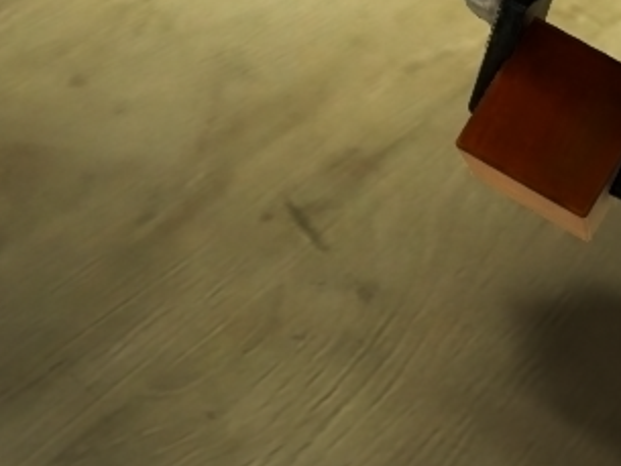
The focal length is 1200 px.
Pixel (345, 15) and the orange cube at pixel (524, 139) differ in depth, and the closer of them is the orange cube at pixel (524, 139).
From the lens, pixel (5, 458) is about 11.6 in away.
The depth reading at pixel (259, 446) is 12.1 in.
